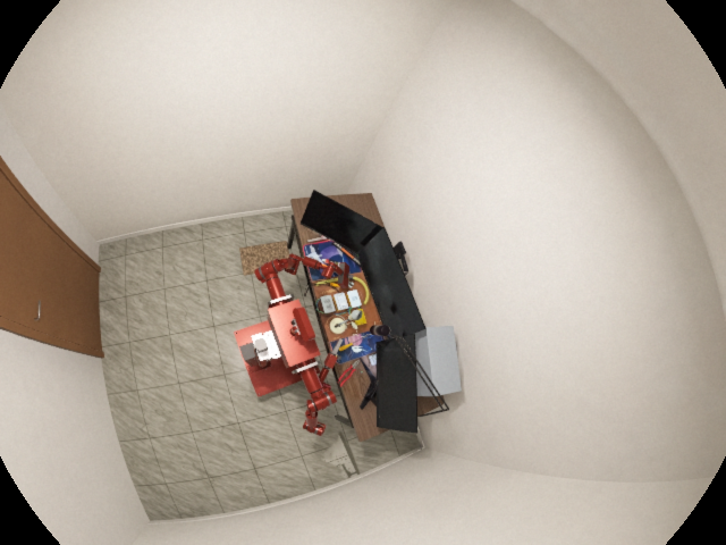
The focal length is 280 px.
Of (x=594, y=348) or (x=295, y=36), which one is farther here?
(x=295, y=36)

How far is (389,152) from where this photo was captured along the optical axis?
215.5cm

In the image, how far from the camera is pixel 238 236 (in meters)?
2.670

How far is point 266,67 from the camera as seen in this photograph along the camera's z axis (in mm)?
1324

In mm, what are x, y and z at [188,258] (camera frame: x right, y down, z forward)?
(-1722, -140, 2404)

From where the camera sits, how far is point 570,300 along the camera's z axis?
1.039 m

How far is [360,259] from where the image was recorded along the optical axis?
1.925m

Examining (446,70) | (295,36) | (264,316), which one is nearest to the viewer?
(295,36)

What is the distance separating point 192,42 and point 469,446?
10.739 feet

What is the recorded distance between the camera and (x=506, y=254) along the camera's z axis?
4.442ft

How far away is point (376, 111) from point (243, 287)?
196.6 centimetres

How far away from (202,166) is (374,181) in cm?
151.2

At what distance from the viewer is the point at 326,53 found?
4.482 ft

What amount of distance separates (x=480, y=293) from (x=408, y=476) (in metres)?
1.646

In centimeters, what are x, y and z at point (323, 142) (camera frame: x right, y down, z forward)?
(-32.9, -109.2, 217.0)

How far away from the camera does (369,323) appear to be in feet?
6.527

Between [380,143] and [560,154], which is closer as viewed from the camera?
[560,154]
